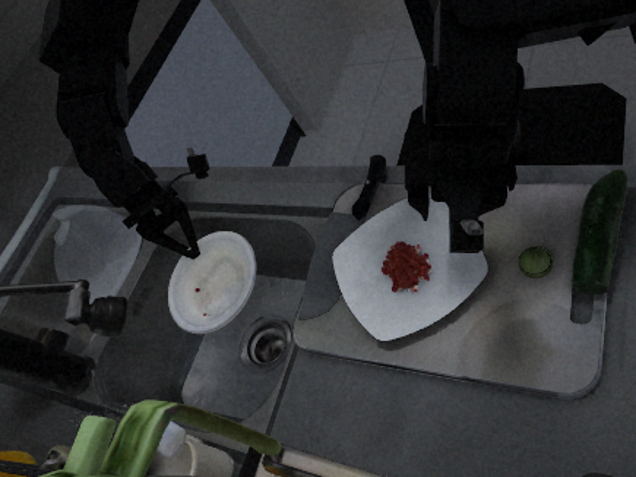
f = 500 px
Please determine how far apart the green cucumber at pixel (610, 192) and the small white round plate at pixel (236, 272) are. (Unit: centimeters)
49.5 cm

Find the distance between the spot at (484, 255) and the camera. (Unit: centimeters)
58.7 cm

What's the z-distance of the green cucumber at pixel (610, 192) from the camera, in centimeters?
53.4 cm

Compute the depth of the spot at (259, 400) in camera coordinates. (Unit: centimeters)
88.7 cm

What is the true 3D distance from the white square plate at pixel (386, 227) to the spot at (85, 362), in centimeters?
54.0 cm

